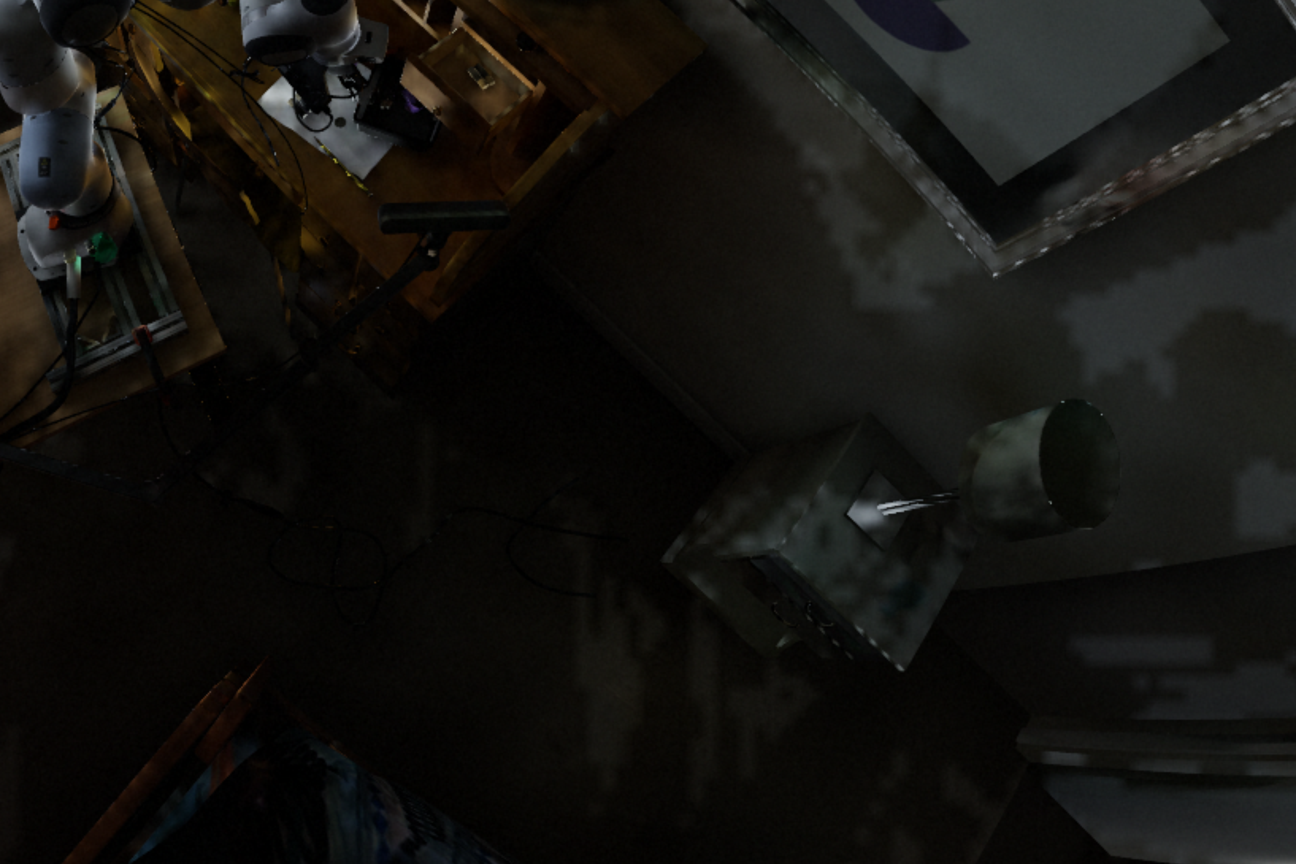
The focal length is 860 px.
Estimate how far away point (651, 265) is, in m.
2.140
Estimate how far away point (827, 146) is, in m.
1.502
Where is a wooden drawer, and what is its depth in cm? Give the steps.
Position in the image: (438, 68)
Edges: (428, 50), (506, 125)
Size in the image = √((506 − 428)² + (125 − 50)²) = 108 px
Real size ≈ 20.0 cm
Distance = focal length × real size ÷ size in the image = 860 × 20.0 ÷ 108 = 159.3 cm
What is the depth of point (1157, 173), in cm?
104.1
